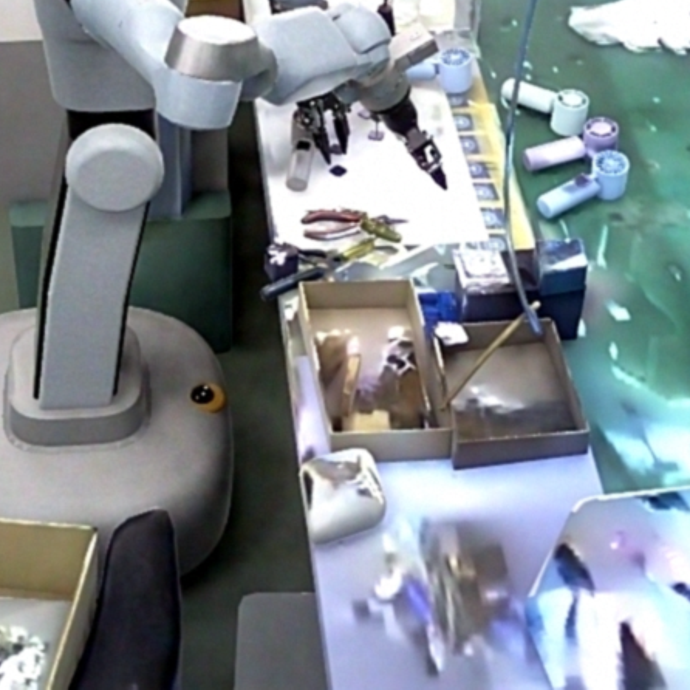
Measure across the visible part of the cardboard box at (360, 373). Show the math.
Actual size ≈ 16.6 cm
Edge pixels: (314, 384), (433, 357)
Apparent size = √((433 - 314)² + (384 - 357)²) = 122 px
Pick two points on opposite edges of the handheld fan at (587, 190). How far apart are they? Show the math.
Actual size ≈ 15.4 cm
Edge pixels: (551, 218), (628, 160)
Apparent size = √((628 - 551)² + (218 - 160)²) = 96 px
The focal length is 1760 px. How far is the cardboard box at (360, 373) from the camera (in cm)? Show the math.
Depth = focal length · actual size / apparent size = 1760 · 16.6 / 122 = 239.5 cm
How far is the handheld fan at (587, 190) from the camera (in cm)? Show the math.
Depth = focal length · actual size / apparent size = 1760 · 15.4 / 96 = 282.3 cm
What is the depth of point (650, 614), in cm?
206.0
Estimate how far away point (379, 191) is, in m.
2.710
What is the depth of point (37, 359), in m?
2.867
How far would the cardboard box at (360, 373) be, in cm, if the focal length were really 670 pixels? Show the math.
Depth = focal length · actual size / apparent size = 670 · 16.6 / 122 = 91.2 cm
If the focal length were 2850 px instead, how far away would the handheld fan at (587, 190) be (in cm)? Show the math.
Depth = focal length · actual size / apparent size = 2850 · 15.4 / 96 = 457.2 cm
